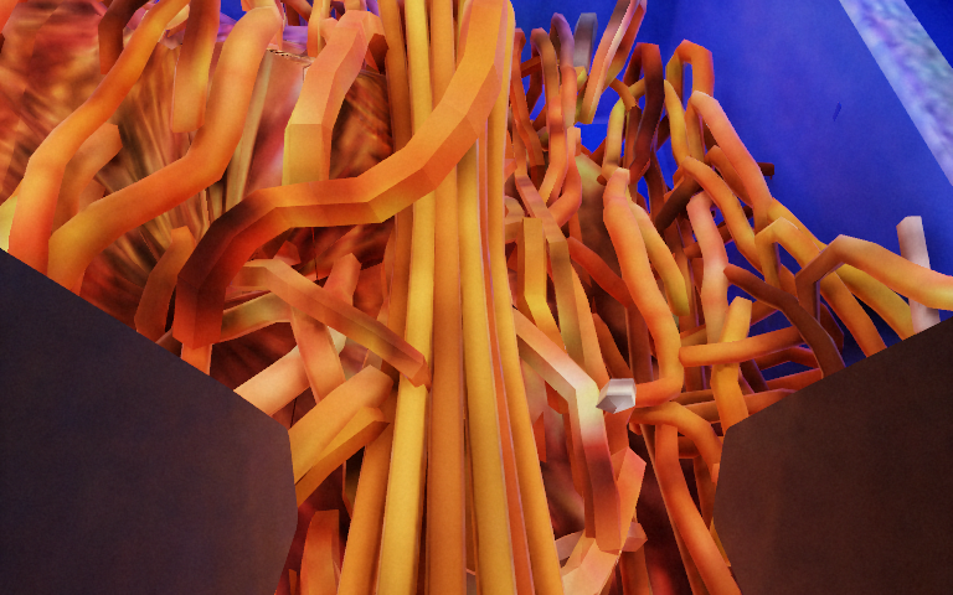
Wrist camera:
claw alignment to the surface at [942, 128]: right by 87 mm; up by 20 mm
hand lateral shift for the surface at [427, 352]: left by 10 mm
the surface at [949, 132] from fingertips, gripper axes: right by 88 mm; up by 19 mm; forward by 81 mm
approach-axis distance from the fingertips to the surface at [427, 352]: 35 mm
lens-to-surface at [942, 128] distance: 145 mm
